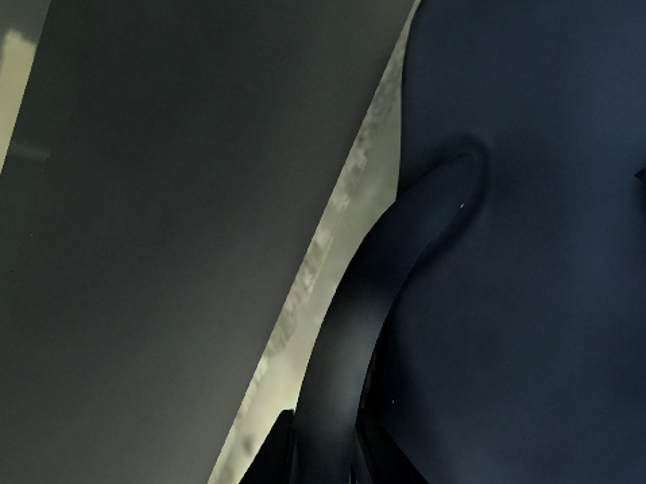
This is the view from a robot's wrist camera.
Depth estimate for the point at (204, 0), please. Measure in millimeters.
77 millimetres
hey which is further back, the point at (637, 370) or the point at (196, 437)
the point at (196, 437)
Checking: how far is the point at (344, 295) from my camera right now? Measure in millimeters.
84 millimetres
